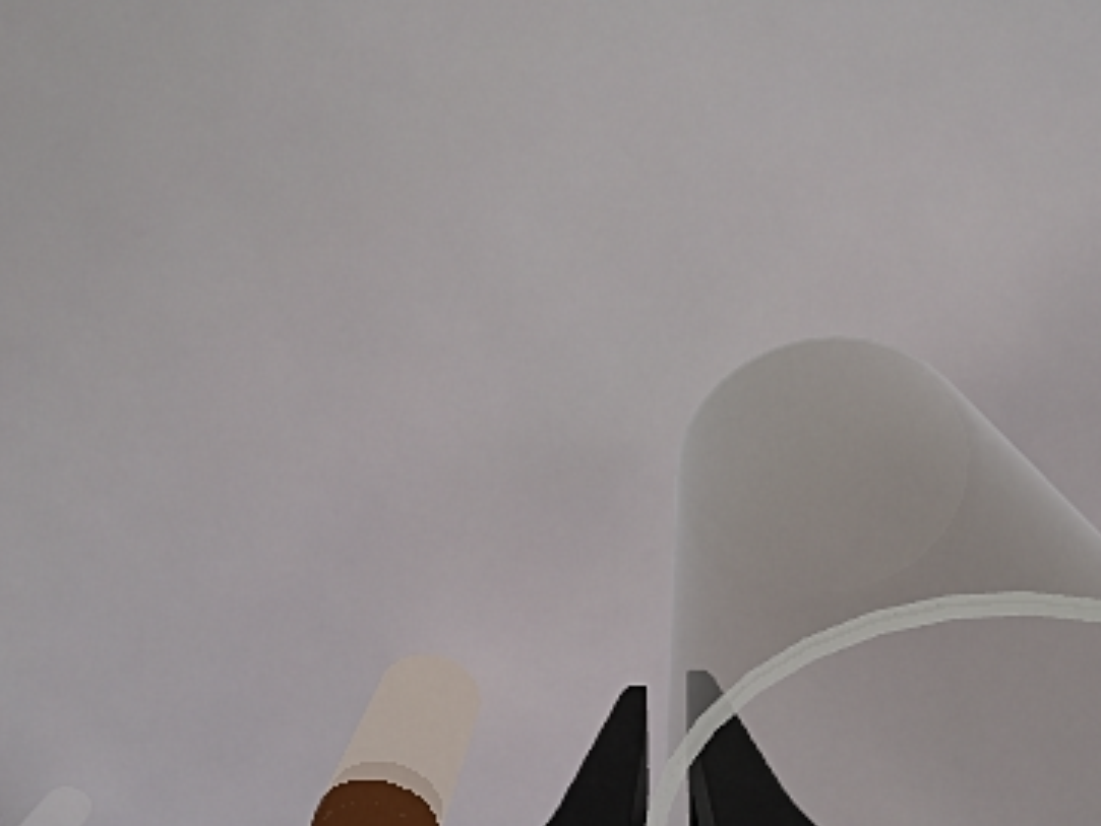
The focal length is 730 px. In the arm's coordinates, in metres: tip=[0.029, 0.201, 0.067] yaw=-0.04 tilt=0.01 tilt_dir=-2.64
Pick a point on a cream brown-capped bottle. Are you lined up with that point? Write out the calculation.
Cream brown-capped bottle: at (413, 696)
Going straight down, the gripper lands at: (667, 368)
Gap right in the image ~ -0.093 m
Gap up in the image ~ -0.117 m
Image right, in the arm's axes = (cos(yaw), sin(yaw)) = (cos(-0.04), sin(-0.04)) = (0.999, -0.040)
Image up, in the arm's axes = (-sin(yaw), cos(yaw)) = (0.040, 0.999)
Move = gap right * image right + gap up * image up = -0.093 * (0.999, -0.040) + (-0.117) * (0.040, 0.999) = (-0.098, -0.113) m
New position = tip + move = (0.029, 0.201) + (-0.098, -0.113) = (-0.069, 0.088) m
Length of the move = sqrt((-0.098)**2 + (-0.113)**2) = 0.150 m
Lined up (within 0.02 m)? 0.150 >= 0.02, so no
